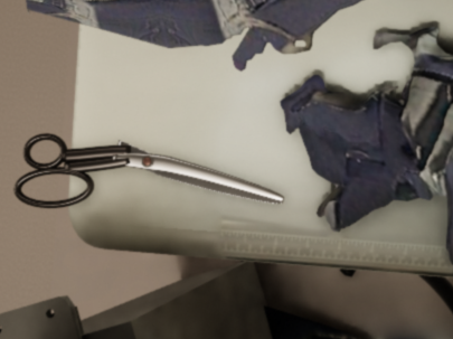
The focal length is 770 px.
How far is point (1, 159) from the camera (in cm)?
152.7
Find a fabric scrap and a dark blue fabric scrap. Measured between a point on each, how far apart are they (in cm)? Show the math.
Fabric scrap: at (303, 104), depth ~ 59.8 cm
Dark blue fabric scrap: at (362, 176), depth ~ 58.1 cm
Difference in the image plane ~ 6.9 cm
Depth difference = 59.8 - 58.1 = 1.7 cm
Straight-line distance = sqrt(difference in the image plane**2 + depth difference**2) = sqrt(6.9**2 + 1.7**2) = 7.1 cm
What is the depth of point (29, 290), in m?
1.482
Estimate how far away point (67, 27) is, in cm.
153.2
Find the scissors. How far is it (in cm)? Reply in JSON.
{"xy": [102, 158], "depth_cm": 64.6}
